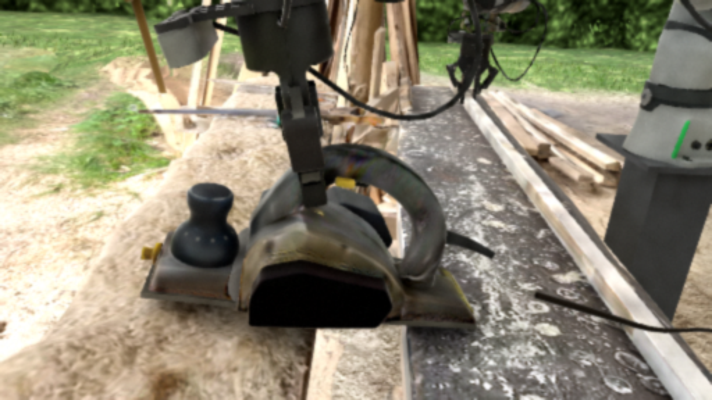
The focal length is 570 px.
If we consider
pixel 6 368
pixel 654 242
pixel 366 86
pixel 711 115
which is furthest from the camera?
pixel 366 86

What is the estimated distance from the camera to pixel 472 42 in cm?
143.8

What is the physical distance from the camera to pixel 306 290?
19.04 inches

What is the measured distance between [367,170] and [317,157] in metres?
0.066

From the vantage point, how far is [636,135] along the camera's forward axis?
3.781 feet

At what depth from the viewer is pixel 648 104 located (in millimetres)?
1124

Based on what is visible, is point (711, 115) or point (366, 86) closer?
point (711, 115)

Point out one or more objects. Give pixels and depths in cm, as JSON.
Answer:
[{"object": "black electric planer", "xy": [248, 270], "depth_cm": 49.6}, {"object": "thin pale wood strip", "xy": [540, 197], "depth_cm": 87.1}]

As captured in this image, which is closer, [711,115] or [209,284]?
[209,284]

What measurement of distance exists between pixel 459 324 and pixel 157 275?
0.288 metres

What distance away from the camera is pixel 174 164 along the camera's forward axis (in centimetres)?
91.2

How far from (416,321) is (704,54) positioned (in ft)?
2.795

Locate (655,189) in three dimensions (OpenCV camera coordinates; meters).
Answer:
(0.601, -0.021, 1.152)

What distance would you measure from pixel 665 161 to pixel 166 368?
1.015m

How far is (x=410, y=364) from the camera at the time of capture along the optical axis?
0.520 metres

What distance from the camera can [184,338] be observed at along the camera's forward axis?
50.0 cm

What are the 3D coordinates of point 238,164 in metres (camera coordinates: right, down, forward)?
(-0.191, -0.058, 0.935)

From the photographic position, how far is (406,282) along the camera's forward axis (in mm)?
559
